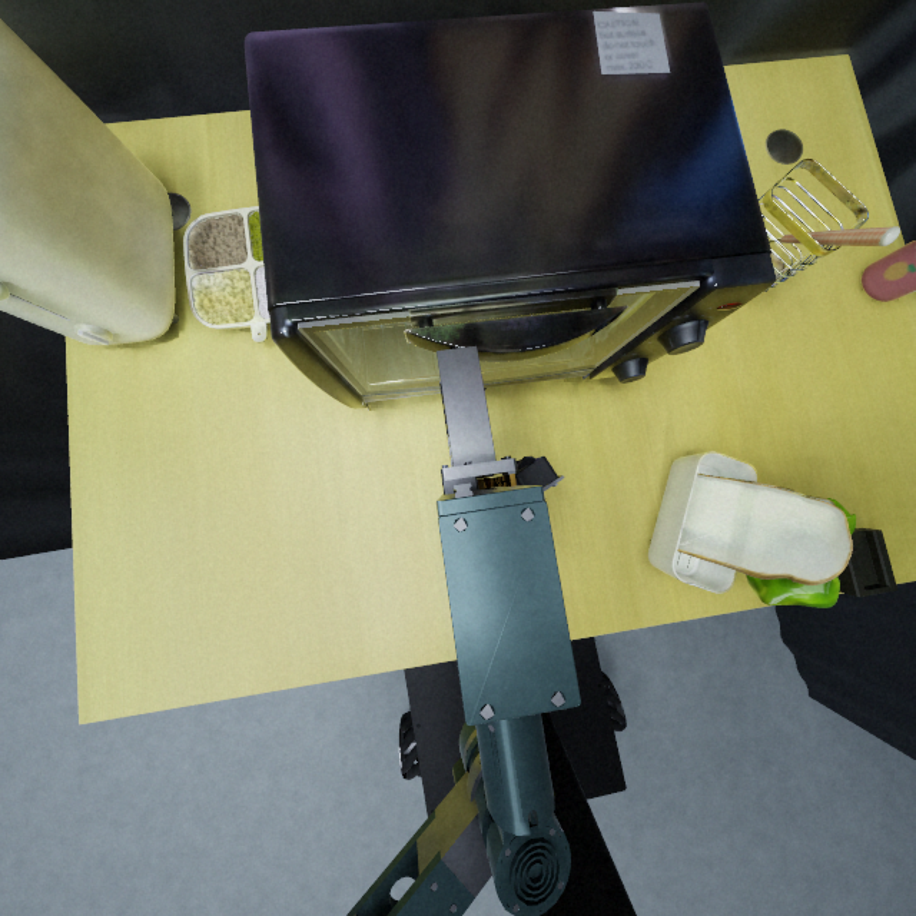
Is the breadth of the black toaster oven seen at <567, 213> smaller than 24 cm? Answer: No.
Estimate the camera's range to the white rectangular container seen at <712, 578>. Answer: Estimated at 35.2 cm.
